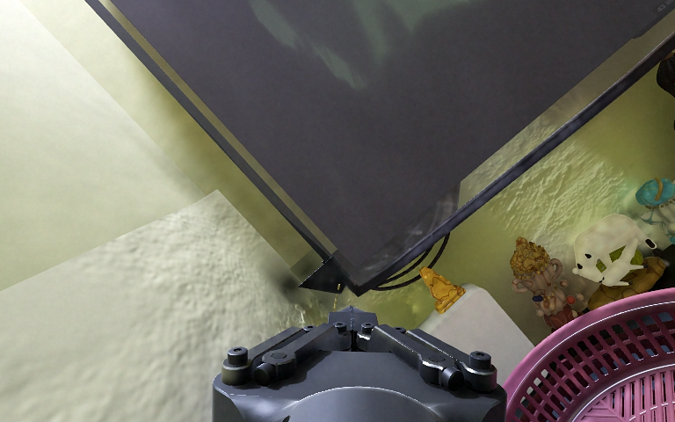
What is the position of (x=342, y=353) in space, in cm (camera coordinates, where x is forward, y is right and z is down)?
(14.3, 0.2, 5.4)

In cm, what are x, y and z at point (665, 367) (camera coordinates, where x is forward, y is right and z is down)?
(35.5, 30.5, 14.6)

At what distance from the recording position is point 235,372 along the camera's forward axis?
11.7 centimetres

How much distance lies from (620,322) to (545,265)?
0.515 ft

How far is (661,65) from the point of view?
0.499 metres

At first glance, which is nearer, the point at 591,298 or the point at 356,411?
the point at 356,411

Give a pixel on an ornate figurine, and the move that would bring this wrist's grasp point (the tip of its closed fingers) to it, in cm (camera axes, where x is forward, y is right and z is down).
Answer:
(525, 260), offset (28.9, 25.0, 0.7)

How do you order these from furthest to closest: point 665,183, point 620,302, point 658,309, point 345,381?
point 665,183
point 620,302
point 658,309
point 345,381

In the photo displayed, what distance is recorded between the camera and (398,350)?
140 mm

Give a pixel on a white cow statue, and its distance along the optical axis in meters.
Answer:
[622,258], 0.522 meters

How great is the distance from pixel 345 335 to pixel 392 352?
24 mm

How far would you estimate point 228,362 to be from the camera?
120mm

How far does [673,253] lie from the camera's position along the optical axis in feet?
1.781

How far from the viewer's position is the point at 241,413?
0.108 metres

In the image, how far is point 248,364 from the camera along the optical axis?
12.0cm

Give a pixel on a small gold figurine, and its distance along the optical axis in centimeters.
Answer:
(439, 287), 51.1 centimeters

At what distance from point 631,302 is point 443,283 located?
8.00 inches

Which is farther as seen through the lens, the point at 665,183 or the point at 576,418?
the point at 665,183

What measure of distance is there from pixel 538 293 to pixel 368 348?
47.1 centimetres

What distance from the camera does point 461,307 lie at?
50.5 centimetres
